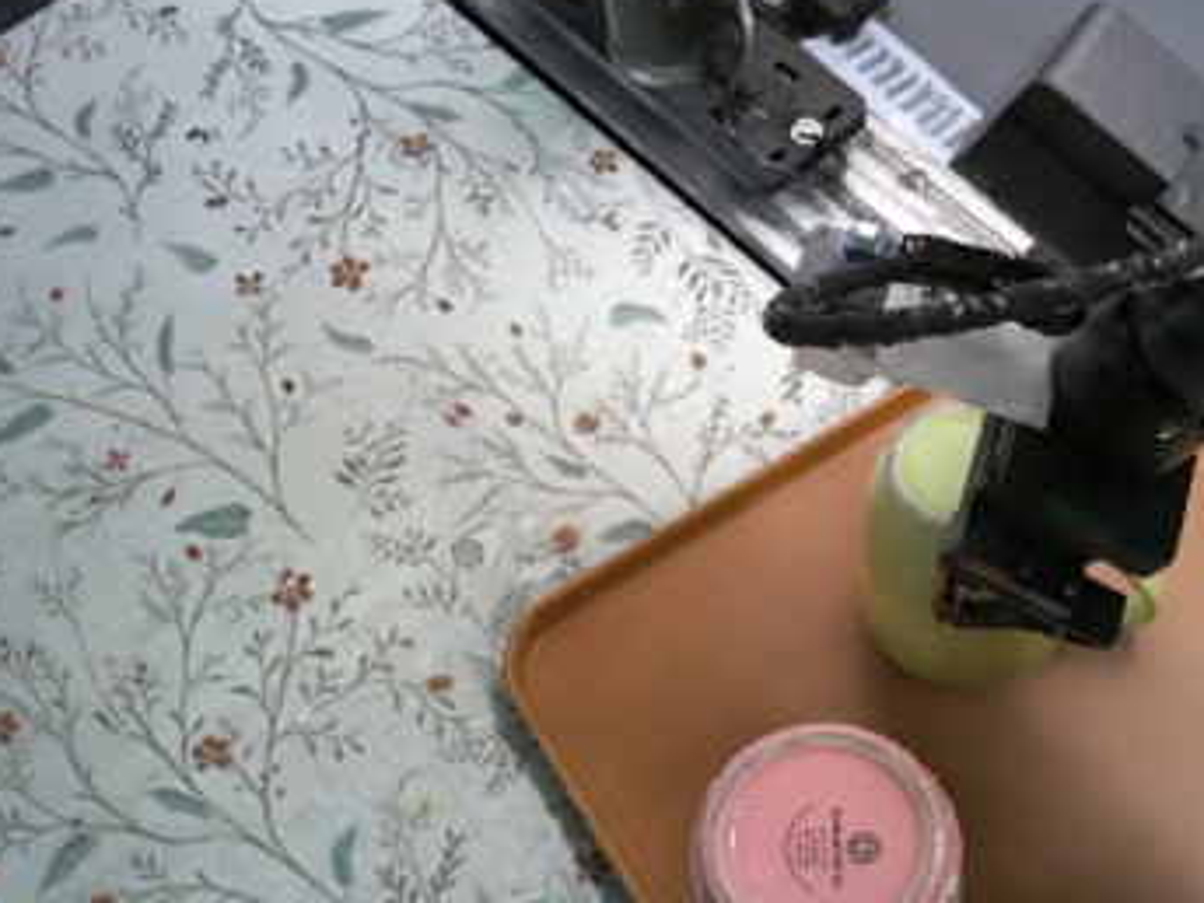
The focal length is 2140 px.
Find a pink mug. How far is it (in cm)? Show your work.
Position in the image: (855, 813)
Opposite edges: (697, 897), (958, 897)
Span in the image = 958 − 697 = 261 px
Physical span ≈ 8.4 cm
Distance = focal length × physical span / span in the image = 2140 × 8.4 / 261 = 68.9 cm
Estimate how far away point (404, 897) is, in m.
0.821
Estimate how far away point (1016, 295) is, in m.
0.544
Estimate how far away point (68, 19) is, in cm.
110.1
